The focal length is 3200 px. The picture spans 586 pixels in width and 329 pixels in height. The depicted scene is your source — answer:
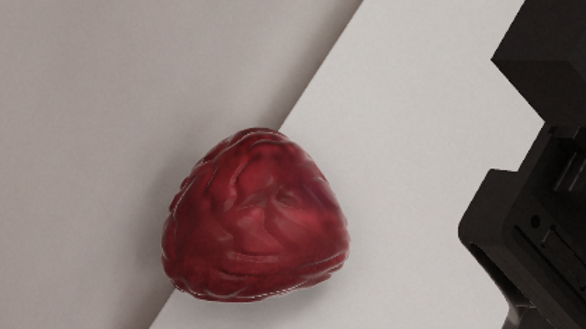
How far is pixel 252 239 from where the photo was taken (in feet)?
3.939

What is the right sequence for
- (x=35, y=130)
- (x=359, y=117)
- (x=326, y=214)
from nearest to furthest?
(x=35, y=130)
(x=326, y=214)
(x=359, y=117)

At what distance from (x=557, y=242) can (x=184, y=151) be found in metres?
0.473

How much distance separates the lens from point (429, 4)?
1311mm

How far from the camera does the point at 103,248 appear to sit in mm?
1226

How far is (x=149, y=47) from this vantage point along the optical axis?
1.193 meters

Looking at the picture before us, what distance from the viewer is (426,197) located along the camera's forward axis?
1.266 meters

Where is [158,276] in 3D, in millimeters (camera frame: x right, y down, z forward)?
(-54, 45, 1284)

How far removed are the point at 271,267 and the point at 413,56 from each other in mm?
138

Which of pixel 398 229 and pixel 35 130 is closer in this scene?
pixel 35 130

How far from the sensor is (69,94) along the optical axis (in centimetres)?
114.8

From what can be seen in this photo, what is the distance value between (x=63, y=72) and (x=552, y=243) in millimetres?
372

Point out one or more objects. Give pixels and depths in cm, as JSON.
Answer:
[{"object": "red apple", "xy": [256, 176], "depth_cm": 120.2}]

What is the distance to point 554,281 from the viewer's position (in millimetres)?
802

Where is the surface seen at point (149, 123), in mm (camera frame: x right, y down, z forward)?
(-55, -16, 1219)

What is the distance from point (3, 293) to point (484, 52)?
9.58 inches

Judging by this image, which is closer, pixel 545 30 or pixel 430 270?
pixel 545 30

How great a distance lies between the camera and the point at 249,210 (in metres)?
1.200
